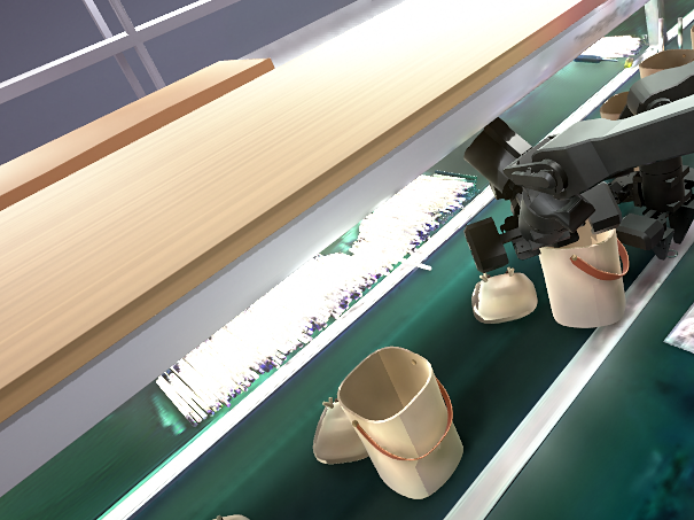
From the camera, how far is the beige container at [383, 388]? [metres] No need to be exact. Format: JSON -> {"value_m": 0.74}
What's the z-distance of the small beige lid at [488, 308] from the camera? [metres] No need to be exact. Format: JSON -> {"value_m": 0.90}
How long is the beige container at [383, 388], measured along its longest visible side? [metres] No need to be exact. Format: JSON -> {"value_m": 0.17}
